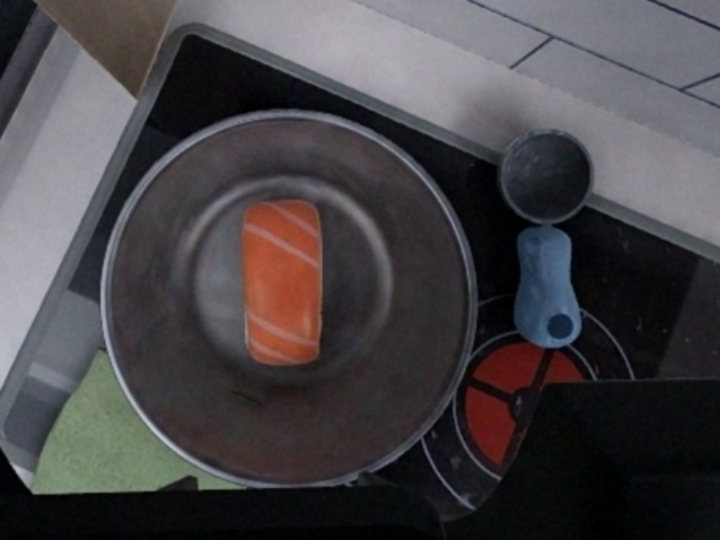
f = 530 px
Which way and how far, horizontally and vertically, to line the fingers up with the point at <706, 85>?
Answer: The move is 14.9 cm to the right and 9.6 cm up.
